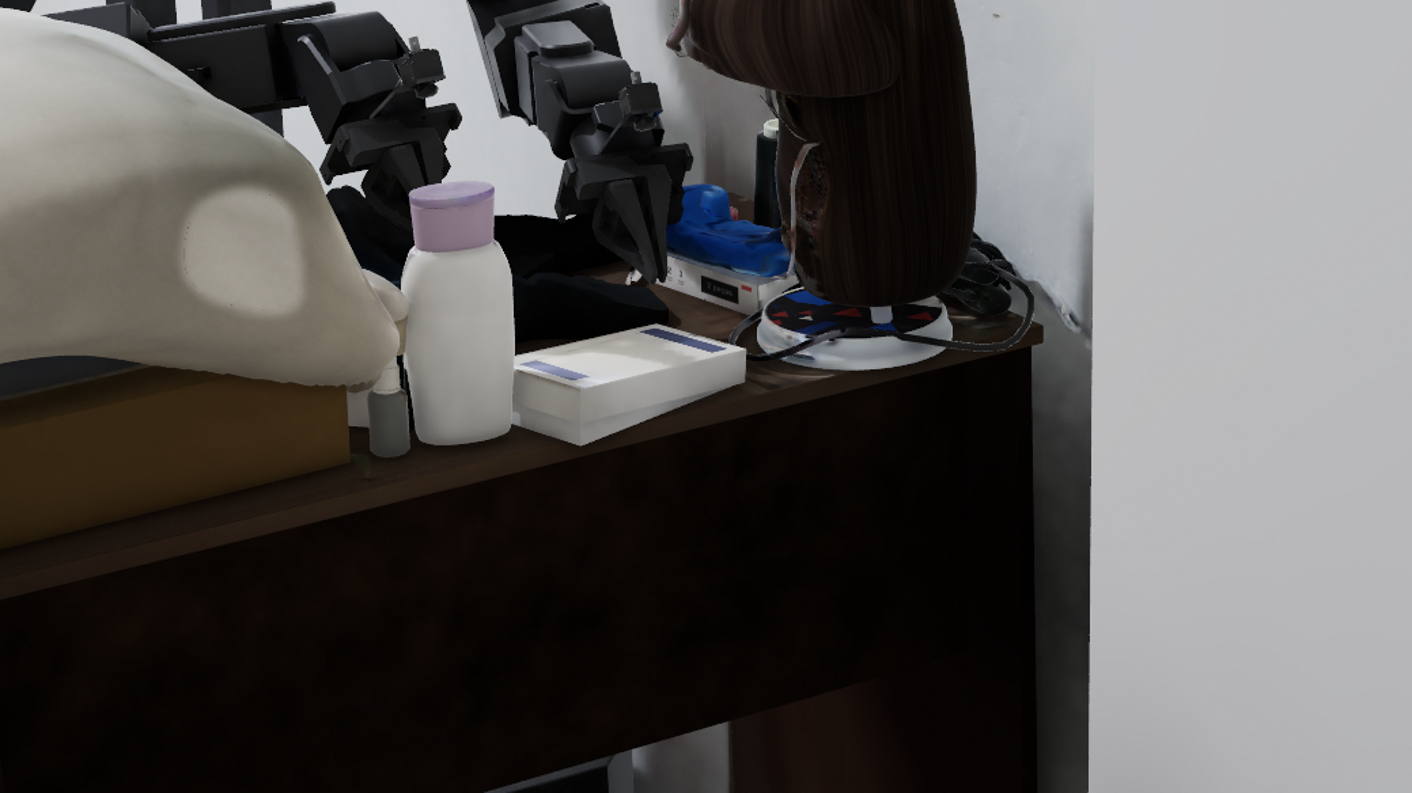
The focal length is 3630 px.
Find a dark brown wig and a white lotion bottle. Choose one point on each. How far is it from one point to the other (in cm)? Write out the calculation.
Dark brown wig: at (782, 26), depth ≈ 263.2 cm
White lotion bottle: at (457, 357), depth ≈ 260.9 cm
Offset across the image ≈ 33.6 cm
Depth offset = 263.2 − 260.9 = 2.3 cm
Straight-line distance = √(offset across the image² + depth offset²) = √(33.6² + 2.3²) = 33.7 cm
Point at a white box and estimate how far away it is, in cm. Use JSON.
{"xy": [536, 420], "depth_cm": 265.4}
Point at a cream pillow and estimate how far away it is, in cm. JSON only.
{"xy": [21, 219], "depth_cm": 234.1}
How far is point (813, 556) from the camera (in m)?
2.87
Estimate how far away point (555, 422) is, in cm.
263.9
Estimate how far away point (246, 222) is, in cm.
241.2
